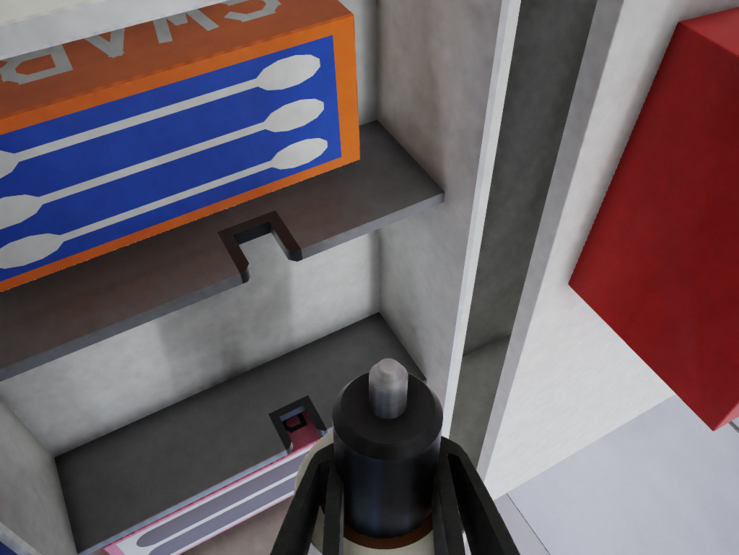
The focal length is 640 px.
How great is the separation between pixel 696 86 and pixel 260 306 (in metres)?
0.150

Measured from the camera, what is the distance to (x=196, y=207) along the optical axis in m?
0.137

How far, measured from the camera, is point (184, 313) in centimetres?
20.7

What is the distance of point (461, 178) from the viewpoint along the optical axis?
0.160 meters

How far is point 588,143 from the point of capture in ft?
0.450

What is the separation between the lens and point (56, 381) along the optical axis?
200 mm

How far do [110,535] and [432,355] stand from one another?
12.1 centimetres

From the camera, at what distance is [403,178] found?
0.571 ft

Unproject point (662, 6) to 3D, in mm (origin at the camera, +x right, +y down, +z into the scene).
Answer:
(54, -50, 119)

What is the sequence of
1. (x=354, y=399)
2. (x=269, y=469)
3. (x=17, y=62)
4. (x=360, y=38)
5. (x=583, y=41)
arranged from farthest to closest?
(x=269, y=469), (x=583, y=41), (x=360, y=38), (x=354, y=399), (x=17, y=62)

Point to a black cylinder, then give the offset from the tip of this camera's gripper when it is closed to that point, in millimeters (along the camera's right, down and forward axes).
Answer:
[402, 454], offset (3, -9, -30)

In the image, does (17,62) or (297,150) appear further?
(297,150)

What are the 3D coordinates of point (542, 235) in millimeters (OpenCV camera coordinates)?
(44, -11, 163)

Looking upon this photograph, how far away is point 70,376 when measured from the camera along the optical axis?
201 millimetres

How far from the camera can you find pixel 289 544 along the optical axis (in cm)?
12.3

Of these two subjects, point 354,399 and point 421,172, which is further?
point 421,172

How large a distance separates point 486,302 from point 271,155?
197 mm
